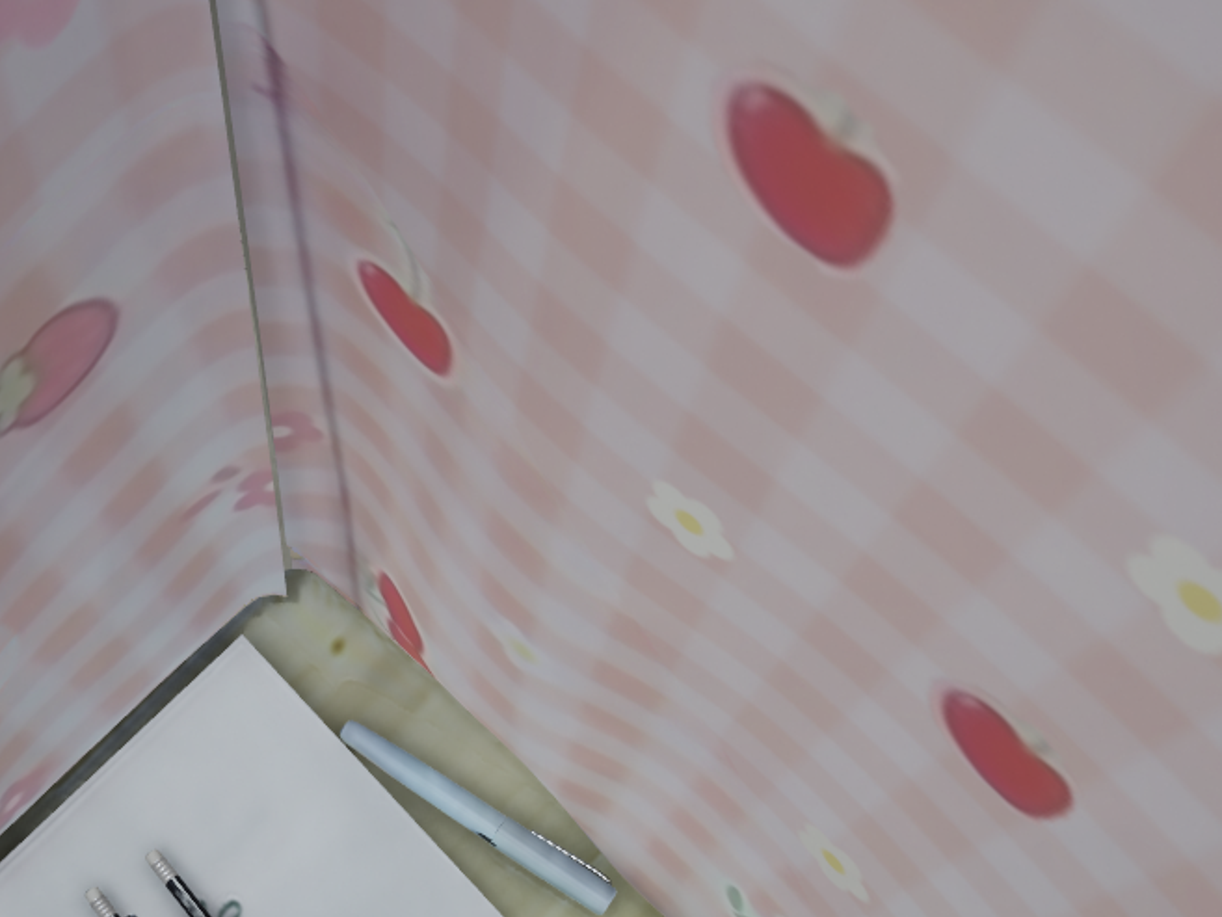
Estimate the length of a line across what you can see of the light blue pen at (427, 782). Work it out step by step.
True span ≈ 8.3 cm
Edges: (342, 725), (497, 829)
Span in the image = √((497 − 342)² + (829 − 725)²) = 187 px
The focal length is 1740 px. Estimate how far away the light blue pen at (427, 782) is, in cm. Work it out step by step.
Depth = focal length × true span ÷ span in the image = 1740 × 8.3 ÷ 187 = 77.2 cm
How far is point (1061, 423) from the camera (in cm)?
31.5
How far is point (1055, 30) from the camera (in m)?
0.249
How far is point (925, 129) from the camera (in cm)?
28.4
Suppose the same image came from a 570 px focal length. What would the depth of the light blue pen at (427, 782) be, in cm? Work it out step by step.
Depth = focal length × true span ÷ span in the image = 570 × 8.3 ÷ 187 = 25.3 cm
